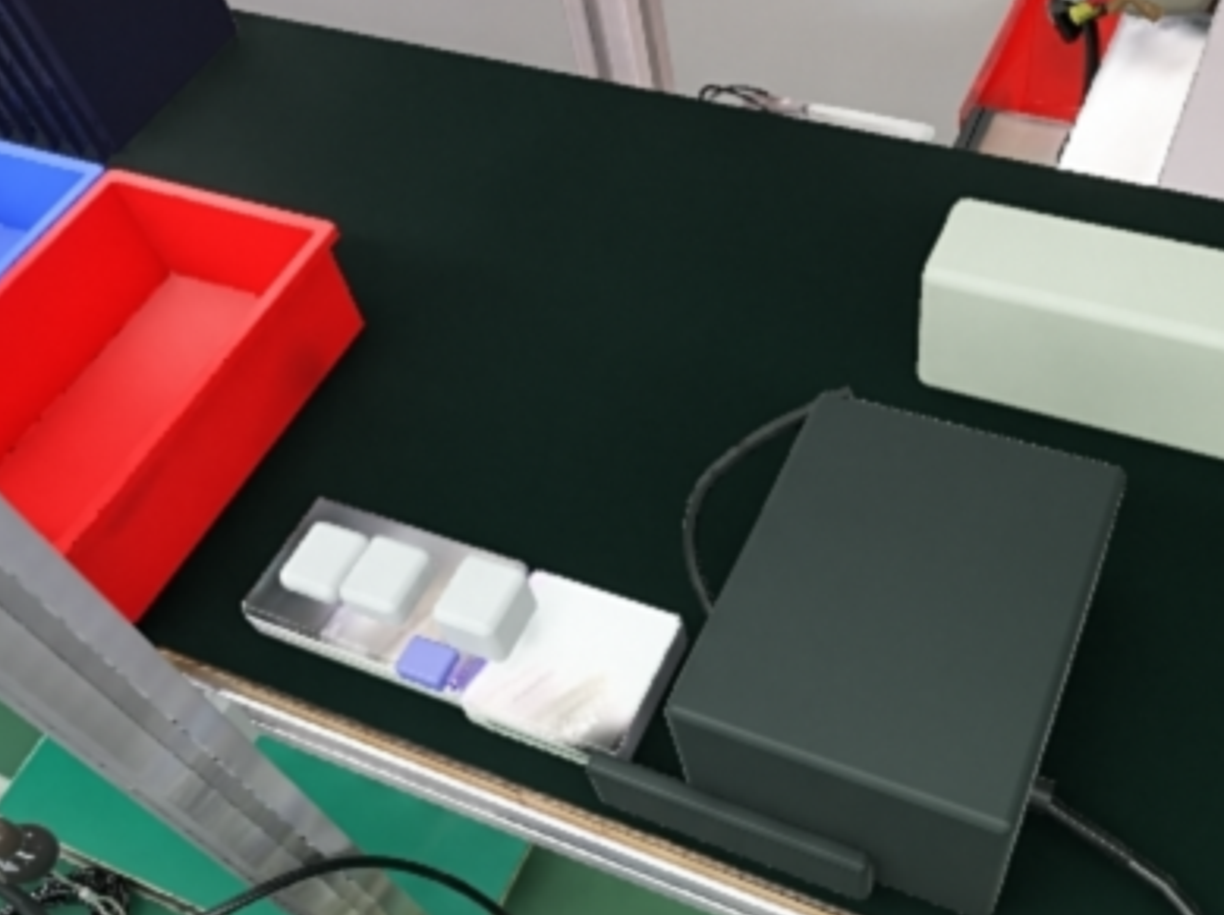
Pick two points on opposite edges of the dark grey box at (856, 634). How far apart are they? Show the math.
Actual size ≈ 16.0 cm
Endpoints: (793, 876), (915, 415)
Apparent size = √((915 − 793)² + (876 − 415)²) = 477 px
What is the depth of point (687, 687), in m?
0.364
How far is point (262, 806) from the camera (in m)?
0.535
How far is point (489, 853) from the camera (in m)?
0.940
